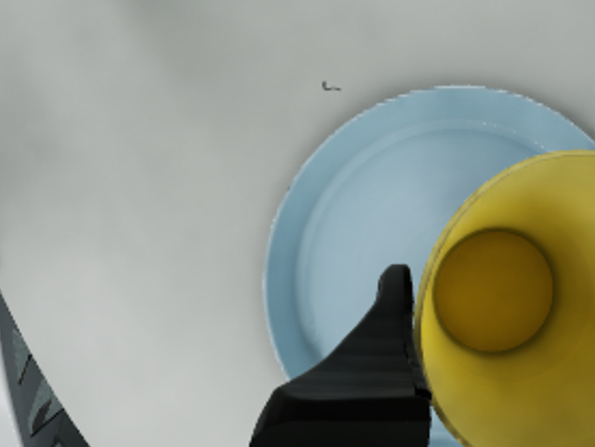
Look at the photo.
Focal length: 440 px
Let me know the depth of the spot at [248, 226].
0.222 m.
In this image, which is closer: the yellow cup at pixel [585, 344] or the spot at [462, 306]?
The yellow cup at pixel [585, 344].
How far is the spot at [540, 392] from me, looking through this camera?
0.118 m.
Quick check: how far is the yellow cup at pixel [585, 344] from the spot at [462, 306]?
0.049 m.
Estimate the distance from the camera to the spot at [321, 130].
0.219 m.
